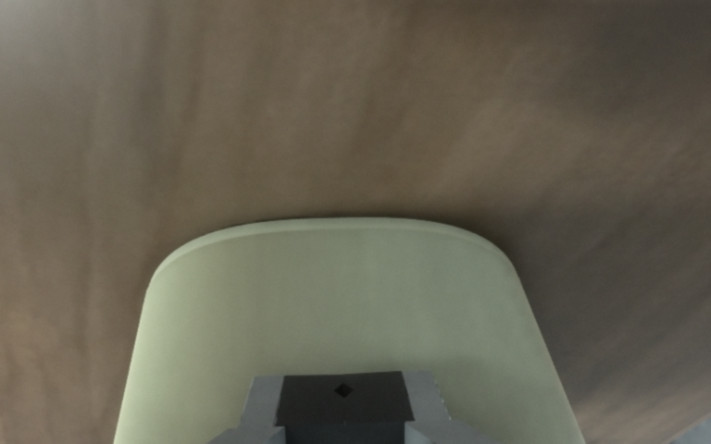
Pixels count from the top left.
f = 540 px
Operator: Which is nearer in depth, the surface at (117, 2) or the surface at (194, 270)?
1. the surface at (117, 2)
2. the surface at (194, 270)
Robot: 1.
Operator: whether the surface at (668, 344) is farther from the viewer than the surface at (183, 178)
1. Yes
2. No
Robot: 1.
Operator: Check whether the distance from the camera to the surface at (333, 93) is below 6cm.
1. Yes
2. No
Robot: 2.
